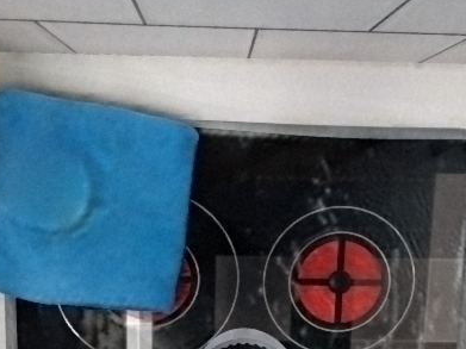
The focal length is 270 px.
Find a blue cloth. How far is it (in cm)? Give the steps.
Position in the image: (53, 160)
Endpoints: (71, 306), (95, 103)
Size in pixels = √((95 - 71)² + (306 - 103)²) = 204 px
True size ≈ 11.2 cm
Depth = focal length × true size / size in pixels = 270 × 11.2 / 204 = 14.8 cm
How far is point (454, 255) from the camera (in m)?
0.158
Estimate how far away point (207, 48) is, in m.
0.139
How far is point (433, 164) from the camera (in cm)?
15.4
